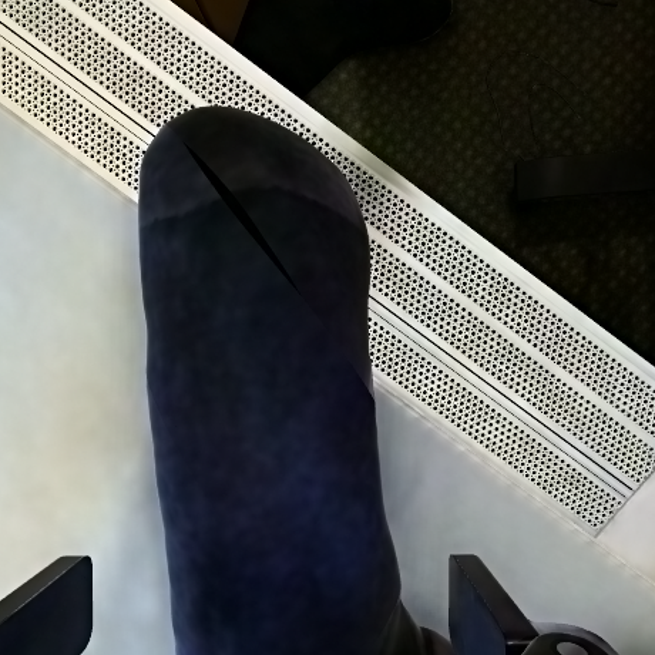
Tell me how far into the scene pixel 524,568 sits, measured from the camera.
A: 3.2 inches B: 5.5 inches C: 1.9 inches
B
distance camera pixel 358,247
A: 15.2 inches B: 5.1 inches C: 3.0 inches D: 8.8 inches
B
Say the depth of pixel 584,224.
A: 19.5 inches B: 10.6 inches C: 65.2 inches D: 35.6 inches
D
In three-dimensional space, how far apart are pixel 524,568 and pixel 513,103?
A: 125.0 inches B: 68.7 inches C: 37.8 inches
C
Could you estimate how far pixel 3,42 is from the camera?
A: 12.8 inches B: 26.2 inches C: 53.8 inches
A
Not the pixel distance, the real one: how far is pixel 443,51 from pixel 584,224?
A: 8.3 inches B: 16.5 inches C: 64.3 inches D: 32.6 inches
B
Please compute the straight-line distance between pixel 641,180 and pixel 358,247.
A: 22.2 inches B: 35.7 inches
B
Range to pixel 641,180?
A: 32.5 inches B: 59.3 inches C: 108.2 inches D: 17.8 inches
A
